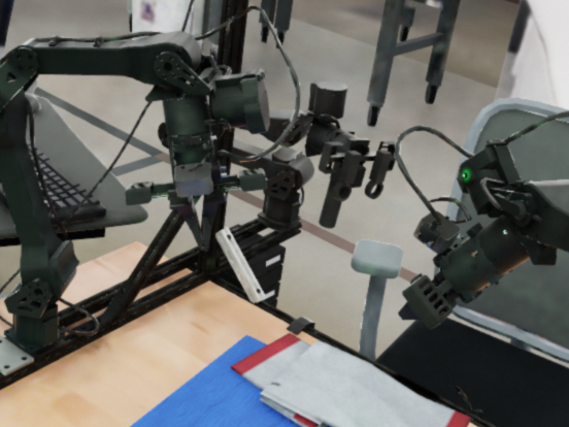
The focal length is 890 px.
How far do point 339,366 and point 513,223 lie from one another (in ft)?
1.263

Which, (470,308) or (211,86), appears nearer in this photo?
(211,86)

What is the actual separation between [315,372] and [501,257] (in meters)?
0.343

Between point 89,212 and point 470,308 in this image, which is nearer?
point 89,212

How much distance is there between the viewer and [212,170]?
3.525 ft

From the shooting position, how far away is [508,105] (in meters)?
2.038

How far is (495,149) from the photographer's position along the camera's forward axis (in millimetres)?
1000

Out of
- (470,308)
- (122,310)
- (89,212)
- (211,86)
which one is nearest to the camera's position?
(211,86)

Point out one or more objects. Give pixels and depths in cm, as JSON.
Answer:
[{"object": "grey cloth", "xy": [334, 378], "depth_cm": 120.1}]

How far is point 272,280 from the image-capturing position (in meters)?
1.736

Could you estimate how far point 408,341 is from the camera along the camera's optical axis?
209.6 cm

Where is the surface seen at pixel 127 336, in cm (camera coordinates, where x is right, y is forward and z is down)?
(-24.7, 139.7, 19.4)

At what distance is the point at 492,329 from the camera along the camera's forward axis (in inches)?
85.17

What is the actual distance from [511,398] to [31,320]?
1.127 meters

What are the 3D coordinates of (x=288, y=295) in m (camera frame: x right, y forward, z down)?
(0.013, 3.146, 0.291)

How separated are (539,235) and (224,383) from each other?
492 millimetres

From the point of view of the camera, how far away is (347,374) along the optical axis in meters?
1.212

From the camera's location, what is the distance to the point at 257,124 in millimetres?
1104
